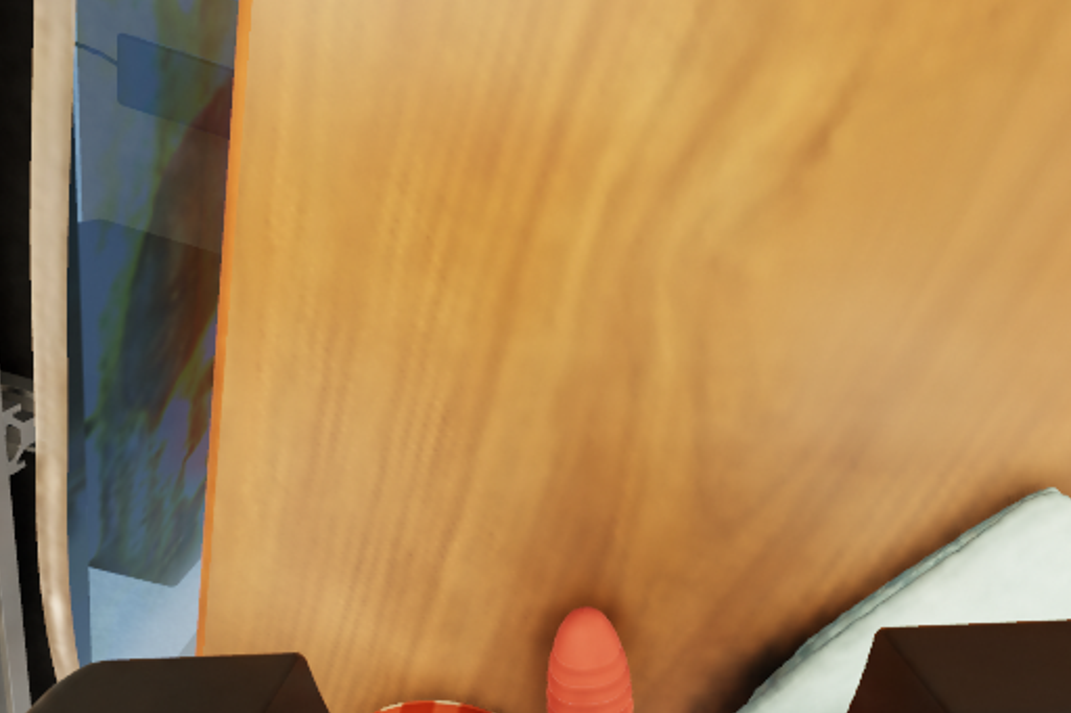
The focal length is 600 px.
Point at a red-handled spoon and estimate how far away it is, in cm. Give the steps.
Location: (582, 638)
Opposite edges: (548, 685), (629, 680)
Span in the image = sqrt((629 - 548)^2 + (685 - 680)^2) = 81 px
Physical span ≈ 2.1 cm
Distance = focal length * physical span / span in the image = 600 * 2.1 / 81 = 15.6 cm
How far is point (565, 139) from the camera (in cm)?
11.2
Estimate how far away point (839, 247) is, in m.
0.119
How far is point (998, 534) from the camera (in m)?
0.135
